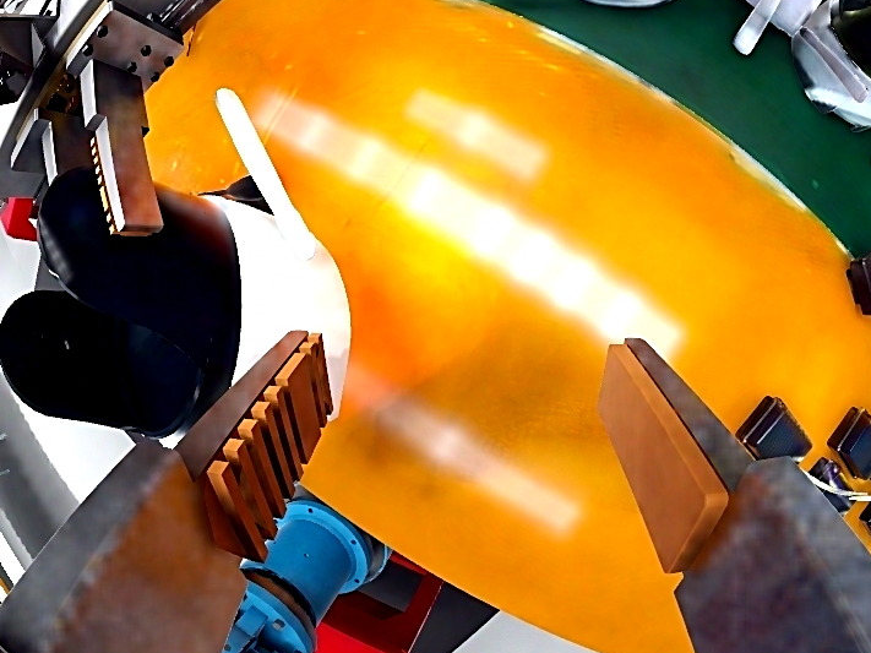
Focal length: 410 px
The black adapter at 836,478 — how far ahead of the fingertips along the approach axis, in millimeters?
Approximately 95 millimeters.
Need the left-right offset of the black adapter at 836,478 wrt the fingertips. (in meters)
Right 0.298 meters.
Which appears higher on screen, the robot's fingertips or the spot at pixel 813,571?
The robot's fingertips.
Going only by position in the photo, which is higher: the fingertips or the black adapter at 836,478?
The fingertips.
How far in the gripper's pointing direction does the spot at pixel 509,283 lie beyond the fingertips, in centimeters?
Approximately 20.6 centimeters.
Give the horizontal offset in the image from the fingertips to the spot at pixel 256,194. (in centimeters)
Left 17.1 centimeters.
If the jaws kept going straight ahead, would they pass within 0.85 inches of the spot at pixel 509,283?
No.
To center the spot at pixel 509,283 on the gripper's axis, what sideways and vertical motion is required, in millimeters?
Right 27 millimeters / down 47 millimeters.
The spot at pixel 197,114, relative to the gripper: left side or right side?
Left.
